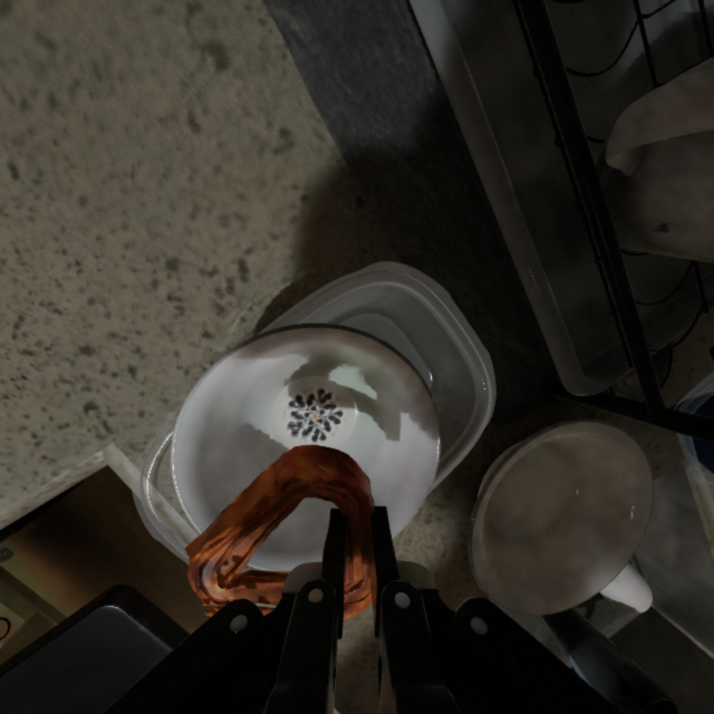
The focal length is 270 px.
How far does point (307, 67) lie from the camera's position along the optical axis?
18.0 centimetres

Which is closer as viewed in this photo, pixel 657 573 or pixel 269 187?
pixel 269 187

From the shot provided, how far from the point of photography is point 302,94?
0.608 feet

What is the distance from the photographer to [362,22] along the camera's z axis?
0.182 meters

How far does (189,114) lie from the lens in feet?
0.576

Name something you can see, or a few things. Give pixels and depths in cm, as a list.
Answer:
- black dish rack (594, 198): 14.4 cm

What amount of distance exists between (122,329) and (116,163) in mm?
105

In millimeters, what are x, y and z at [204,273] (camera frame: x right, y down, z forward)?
(-107, -58, 191)

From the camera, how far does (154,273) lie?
0.608ft

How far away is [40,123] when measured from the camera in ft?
0.534

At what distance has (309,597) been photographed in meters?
0.076

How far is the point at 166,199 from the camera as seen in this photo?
18.0 cm

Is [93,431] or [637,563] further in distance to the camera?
[637,563]

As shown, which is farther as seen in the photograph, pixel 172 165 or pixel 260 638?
pixel 172 165

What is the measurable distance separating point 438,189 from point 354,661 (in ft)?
1.420

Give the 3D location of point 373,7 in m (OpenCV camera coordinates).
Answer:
(0.011, -0.233, 0.182)

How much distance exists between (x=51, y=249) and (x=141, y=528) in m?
1.307

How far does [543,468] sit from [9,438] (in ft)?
1.410
